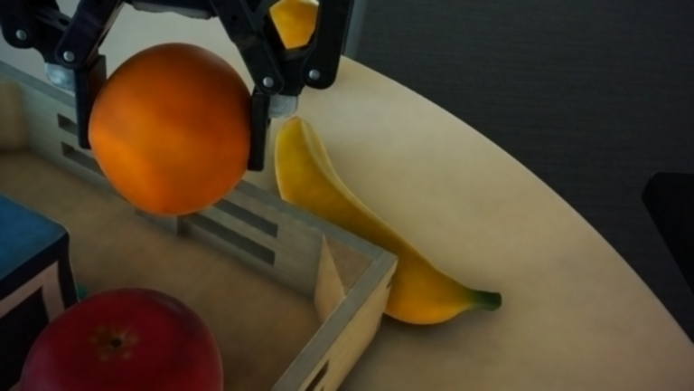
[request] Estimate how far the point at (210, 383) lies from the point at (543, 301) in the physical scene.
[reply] 8.4 inches
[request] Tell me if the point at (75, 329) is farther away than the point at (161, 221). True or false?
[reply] false
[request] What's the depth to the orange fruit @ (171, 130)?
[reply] 11.7 inches
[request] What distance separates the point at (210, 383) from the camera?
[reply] 11.4 inches
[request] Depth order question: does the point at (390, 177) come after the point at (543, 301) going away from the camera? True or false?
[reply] true
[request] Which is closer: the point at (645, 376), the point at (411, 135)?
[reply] the point at (645, 376)
